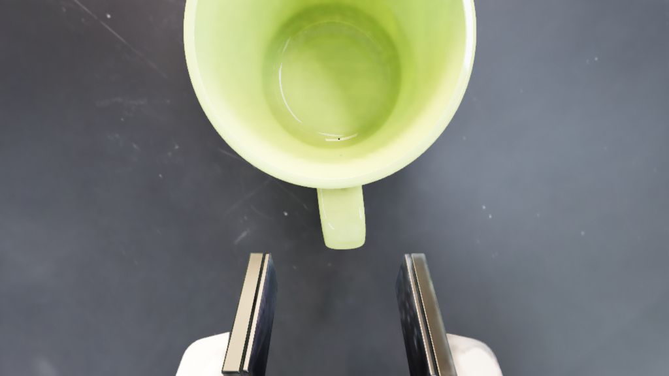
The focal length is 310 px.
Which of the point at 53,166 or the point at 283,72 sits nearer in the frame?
the point at 283,72

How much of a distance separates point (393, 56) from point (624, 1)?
13.7 centimetres

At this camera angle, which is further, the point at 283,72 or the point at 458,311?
the point at 458,311

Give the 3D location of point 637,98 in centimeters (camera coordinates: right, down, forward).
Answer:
(18.3, -5.4, 18.8)

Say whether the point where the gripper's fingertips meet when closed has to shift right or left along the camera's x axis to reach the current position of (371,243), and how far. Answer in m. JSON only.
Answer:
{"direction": "right", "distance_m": 0.023}

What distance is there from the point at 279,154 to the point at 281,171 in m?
0.012

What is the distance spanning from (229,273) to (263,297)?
0.133 m

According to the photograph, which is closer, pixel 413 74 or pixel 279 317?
pixel 413 74

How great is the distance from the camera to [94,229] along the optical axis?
0.671 ft

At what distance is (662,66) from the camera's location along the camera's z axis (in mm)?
184

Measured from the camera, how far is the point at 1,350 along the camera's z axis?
0.224 metres

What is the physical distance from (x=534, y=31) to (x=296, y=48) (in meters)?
0.137

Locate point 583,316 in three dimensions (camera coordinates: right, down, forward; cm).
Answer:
(17.5, 9.0, 21.9)

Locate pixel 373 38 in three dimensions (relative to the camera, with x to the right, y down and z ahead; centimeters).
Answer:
(2.1, -8.1, 16.9)

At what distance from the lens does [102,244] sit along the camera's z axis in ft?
0.678

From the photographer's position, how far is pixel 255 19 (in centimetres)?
13.0

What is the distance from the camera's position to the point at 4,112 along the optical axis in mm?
189

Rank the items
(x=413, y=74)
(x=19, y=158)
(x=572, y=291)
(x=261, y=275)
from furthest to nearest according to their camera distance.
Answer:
(x=572, y=291), (x=19, y=158), (x=413, y=74), (x=261, y=275)

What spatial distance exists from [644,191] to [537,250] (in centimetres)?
7.5

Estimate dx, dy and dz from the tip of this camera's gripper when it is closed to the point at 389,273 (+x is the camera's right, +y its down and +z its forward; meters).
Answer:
(0.036, 0.031, 0.100)

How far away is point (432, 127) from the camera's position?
9.7cm

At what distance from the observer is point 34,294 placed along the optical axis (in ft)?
0.703

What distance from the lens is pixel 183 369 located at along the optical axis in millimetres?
79

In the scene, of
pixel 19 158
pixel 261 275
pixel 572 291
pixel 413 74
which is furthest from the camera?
pixel 572 291

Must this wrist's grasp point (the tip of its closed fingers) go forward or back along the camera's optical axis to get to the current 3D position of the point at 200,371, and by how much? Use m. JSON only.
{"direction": "back", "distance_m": 0.033}

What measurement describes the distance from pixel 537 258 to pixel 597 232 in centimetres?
4.1

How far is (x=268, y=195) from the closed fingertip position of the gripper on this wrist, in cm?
10.1
